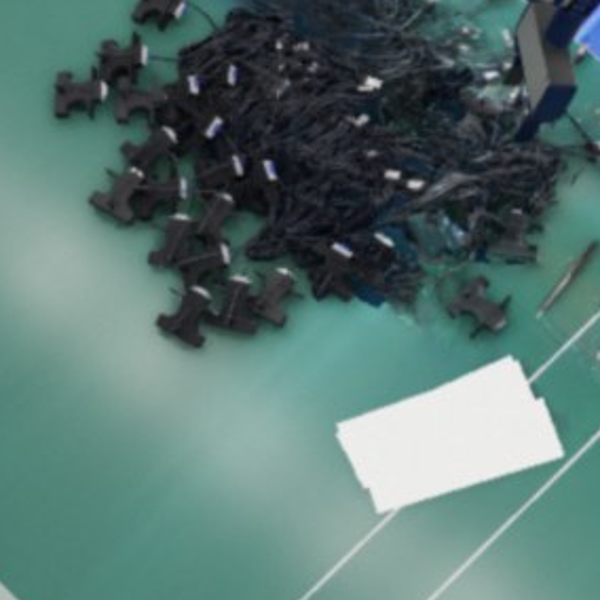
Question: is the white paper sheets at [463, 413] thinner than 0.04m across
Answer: No.

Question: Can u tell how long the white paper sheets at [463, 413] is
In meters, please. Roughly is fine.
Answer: 0.3

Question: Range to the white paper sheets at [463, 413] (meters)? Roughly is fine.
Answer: 4.4

